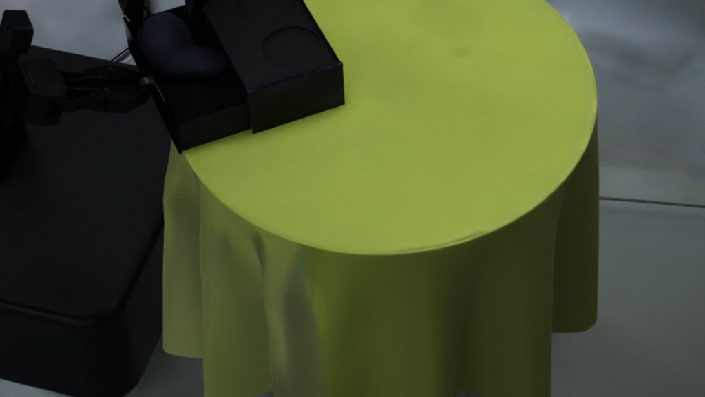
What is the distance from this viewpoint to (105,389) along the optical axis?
2674 millimetres

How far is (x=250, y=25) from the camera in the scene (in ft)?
7.542

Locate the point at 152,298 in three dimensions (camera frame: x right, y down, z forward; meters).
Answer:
(-0.337, 0.168, 2.696)

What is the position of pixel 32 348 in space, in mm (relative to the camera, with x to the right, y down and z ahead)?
(-526, 246, 2627)

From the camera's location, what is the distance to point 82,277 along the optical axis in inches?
102.12

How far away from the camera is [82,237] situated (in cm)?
264.9

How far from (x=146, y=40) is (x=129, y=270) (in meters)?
0.453

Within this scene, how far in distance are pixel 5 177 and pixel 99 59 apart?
12.35 inches

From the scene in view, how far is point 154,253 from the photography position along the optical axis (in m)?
2.659

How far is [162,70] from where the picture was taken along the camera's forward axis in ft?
7.560

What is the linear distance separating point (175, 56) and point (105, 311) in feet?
1.562

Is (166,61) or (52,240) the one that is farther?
(52,240)

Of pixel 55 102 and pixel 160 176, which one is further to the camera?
pixel 160 176

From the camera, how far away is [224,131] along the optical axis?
7.348 ft

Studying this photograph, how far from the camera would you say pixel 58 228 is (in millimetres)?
2663

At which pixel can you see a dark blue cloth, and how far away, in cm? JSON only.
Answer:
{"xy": [166, 28], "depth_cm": 231.2}

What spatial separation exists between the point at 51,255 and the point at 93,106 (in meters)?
0.479

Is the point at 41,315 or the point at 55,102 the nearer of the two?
the point at 55,102
